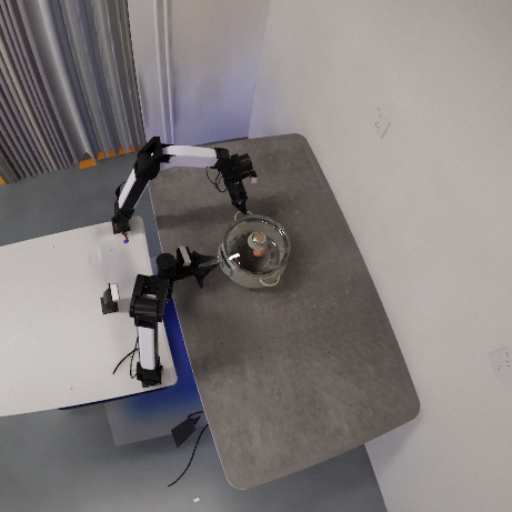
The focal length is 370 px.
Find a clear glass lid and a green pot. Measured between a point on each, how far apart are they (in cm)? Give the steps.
Clear glass lid: pixel (252, 247), depth ≈ 123.5 cm
Green pot: pixel (234, 277), depth ≈ 127.8 cm
Difference in the image plane ≈ 12.3 cm
Depth difference = 127.8 - 123.5 = 4.3 cm
Total distance = √(difference in the image plane² + depth difference²) = √(12.3² + 4.3²) = 13.0 cm
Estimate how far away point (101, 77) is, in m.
1.82
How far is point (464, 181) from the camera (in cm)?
85.0
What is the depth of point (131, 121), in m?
2.17
